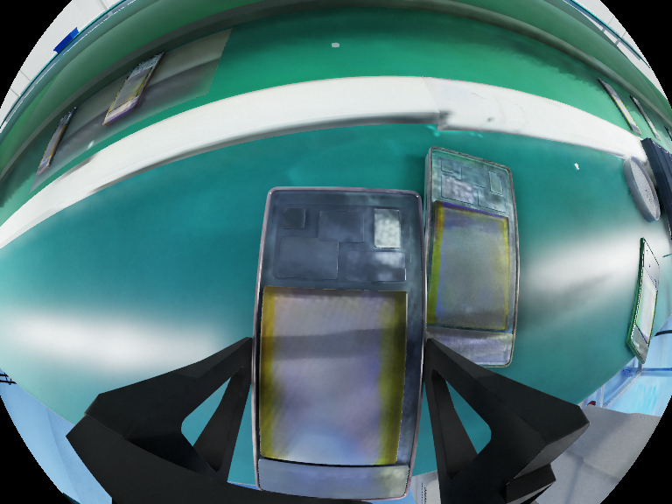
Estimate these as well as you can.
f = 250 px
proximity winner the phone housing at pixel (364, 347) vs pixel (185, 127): phone housing at pixel (364, 347)
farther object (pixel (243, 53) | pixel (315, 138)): pixel (243, 53)
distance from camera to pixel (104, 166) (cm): 20
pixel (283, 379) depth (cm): 10
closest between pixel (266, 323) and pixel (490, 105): pixel (266, 323)
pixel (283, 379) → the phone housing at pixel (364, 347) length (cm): 4
